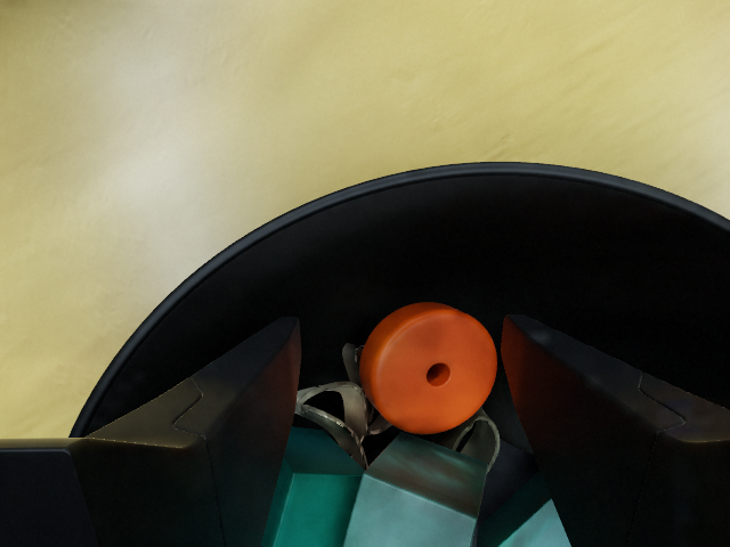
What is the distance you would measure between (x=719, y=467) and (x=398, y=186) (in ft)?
0.194

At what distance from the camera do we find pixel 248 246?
8.7 cm

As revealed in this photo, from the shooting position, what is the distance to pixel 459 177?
8.7 cm

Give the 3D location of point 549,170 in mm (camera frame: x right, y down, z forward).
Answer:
(32, -18, 86)

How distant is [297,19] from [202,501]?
0.451ft

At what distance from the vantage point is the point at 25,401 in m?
0.157

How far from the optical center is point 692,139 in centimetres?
15.2

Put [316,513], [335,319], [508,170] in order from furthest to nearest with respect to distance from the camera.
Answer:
[335,319] → [316,513] → [508,170]

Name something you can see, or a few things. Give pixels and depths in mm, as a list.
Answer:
- small orange toy (443,359): 132 mm

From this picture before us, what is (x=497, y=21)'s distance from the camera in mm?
149

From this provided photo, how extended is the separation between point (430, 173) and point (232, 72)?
0.094 metres

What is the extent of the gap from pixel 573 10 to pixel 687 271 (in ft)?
0.297

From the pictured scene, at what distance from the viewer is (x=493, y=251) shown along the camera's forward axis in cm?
12.8

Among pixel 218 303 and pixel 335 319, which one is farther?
pixel 335 319

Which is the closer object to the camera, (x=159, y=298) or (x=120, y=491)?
(x=120, y=491)

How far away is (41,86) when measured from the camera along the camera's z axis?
0.150m

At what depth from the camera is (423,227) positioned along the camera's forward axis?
116 mm

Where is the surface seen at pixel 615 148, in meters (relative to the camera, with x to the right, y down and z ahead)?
(0.077, -0.039, 0.152)
